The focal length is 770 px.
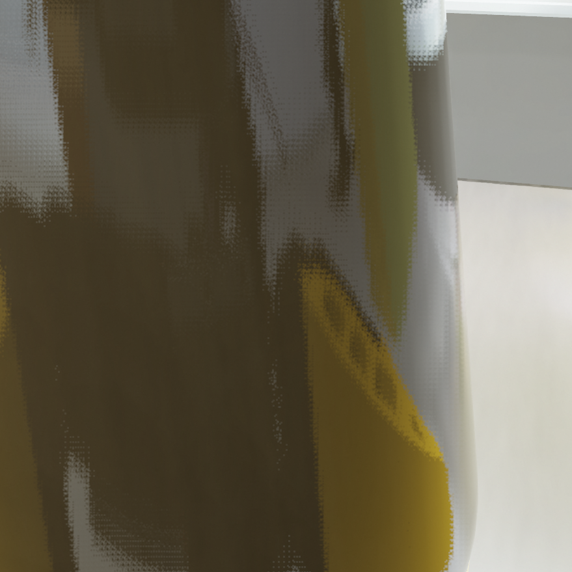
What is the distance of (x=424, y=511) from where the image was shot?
6.6cm

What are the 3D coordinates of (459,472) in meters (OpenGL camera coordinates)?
(0.016, -0.017, -0.071)

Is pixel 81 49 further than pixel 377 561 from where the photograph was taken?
No

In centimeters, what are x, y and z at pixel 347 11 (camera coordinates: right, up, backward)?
(0.4, 1.6, -4.5)

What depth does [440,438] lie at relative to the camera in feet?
0.214

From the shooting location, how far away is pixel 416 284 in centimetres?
5.7

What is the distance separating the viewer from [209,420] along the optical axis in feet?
0.167

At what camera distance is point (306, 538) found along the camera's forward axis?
5.8 cm

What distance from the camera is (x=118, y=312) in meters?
0.047

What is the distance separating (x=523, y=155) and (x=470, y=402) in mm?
344

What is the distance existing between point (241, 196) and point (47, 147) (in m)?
0.011

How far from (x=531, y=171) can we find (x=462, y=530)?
1.148ft

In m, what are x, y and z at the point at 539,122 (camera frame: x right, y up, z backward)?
(0.126, 0.081, -0.382)

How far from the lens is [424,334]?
5.9cm

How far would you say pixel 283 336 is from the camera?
0.165 ft

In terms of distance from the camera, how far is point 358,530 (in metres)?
0.060

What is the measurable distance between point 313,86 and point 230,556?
0.110ft
